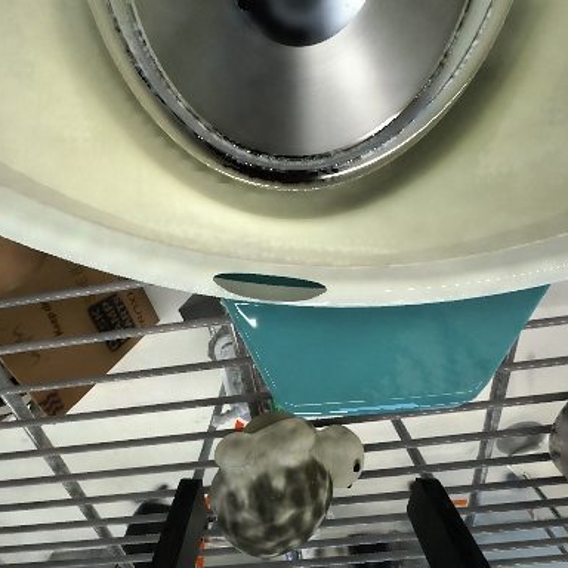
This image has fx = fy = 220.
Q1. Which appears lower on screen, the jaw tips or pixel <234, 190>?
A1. The jaw tips are lower in the image.

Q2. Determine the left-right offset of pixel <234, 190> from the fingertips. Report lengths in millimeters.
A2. Around 25 mm left.

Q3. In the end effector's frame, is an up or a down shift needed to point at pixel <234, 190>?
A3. It's up.

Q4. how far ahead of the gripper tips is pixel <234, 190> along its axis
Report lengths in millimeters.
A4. About 8 mm.

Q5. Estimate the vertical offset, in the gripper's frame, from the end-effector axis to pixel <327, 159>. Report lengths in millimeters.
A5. It's 118 mm up.

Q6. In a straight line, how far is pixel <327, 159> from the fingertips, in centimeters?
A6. It's 11.8 cm.

